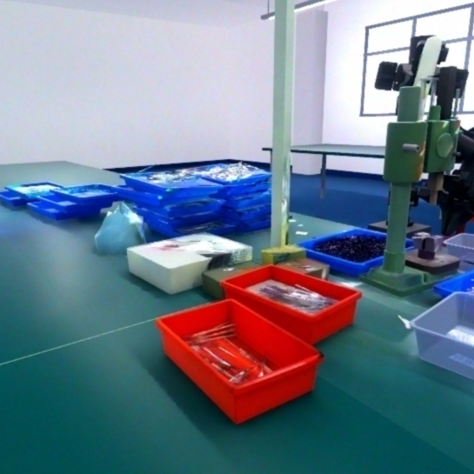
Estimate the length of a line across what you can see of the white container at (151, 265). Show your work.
Physical size ~ 27.6 cm
Opposite edges: (134, 274), (252, 249)
Size in the image = sqrt((252 - 134)**2 + (274 - 249)**2) = 121 px
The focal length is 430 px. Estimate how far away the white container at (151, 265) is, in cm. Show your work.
Distance = focal length * physical size / size in the image = 430 * 27.6 / 121 = 98.1 cm
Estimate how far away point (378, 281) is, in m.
0.89
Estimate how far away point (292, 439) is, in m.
0.47
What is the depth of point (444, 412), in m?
0.51
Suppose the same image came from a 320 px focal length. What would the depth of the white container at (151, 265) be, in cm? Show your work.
Distance = focal length * physical size / size in the image = 320 * 27.6 / 121 = 73.0 cm
